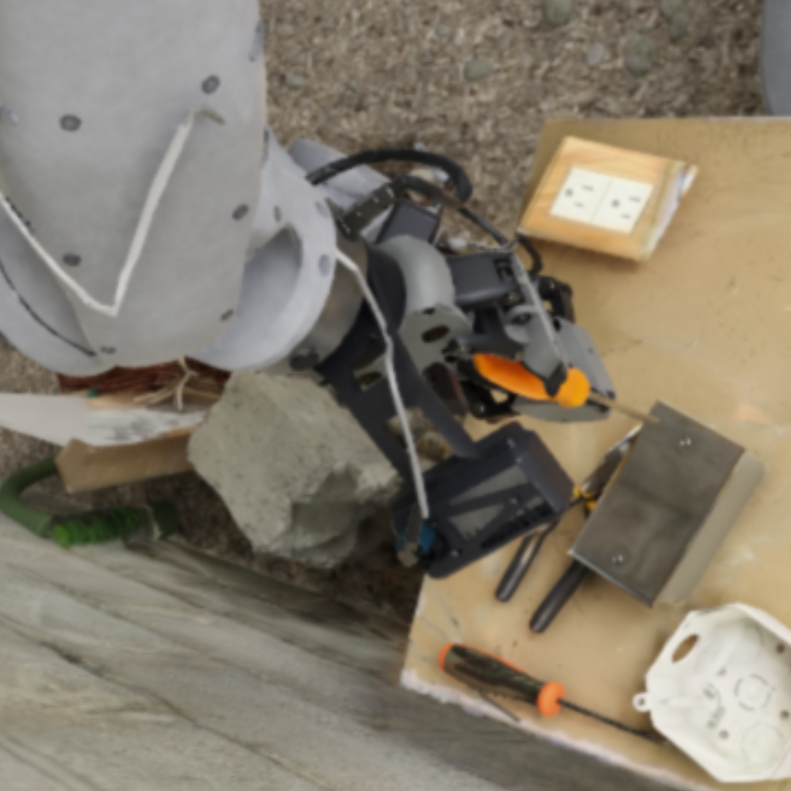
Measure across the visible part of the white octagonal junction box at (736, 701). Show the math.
Actual size ≈ 9.2 cm
Edges: (694, 760), (788, 630)
Size in pixels = √((788 - 694)² + (760 - 630)²) = 160 px
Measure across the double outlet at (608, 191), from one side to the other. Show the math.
Actual size ≈ 7.1 cm
Edges: (595, 252), (619, 147)
Size in pixels = √((619 - 595)² + (252 - 147)²) = 108 px
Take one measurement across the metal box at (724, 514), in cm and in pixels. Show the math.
Actual size ≈ 10.0 cm
Edges: (671, 603), (758, 460)
Size in pixels = √((758 - 671)² + (603 - 460)²) = 167 px
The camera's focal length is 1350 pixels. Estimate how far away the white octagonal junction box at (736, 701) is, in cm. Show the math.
Depth = focal length × actual size / size in pixels = 1350 × 9.2 / 160 = 77.6 cm
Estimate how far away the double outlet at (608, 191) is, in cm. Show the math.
Depth = focal length × actual size / size in pixels = 1350 × 7.1 / 108 = 88.8 cm
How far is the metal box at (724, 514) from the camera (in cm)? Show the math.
Depth = focal length × actual size / size in pixels = 1350 × 10.0 / 167 = 80.8 cm
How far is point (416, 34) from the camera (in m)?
2.030
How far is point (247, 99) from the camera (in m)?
0.365
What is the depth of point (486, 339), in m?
0.588
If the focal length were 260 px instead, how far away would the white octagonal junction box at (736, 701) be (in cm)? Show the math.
Depth = focal length × actual size / size in pixels = 260 × 9.2 / 160 = 14.9 cm
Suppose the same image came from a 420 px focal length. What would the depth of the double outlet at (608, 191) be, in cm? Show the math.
Depth = focal length × actual size / size in pixels = 420 × 7.1 / 108 = 27.6 cm
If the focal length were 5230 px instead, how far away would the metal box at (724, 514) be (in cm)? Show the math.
Depth = focal length × actual size / size in pixels = 5230 × 10.0 / 167 = 313.2 cm
